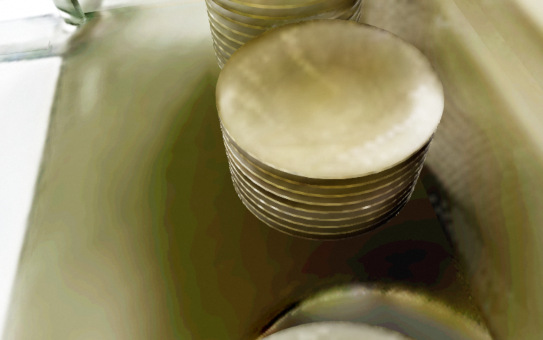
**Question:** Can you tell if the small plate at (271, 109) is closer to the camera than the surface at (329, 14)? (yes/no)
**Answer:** yes

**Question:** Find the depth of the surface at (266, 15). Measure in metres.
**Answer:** 0.309

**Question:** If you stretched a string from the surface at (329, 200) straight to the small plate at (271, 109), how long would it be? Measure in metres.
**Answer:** 0.070

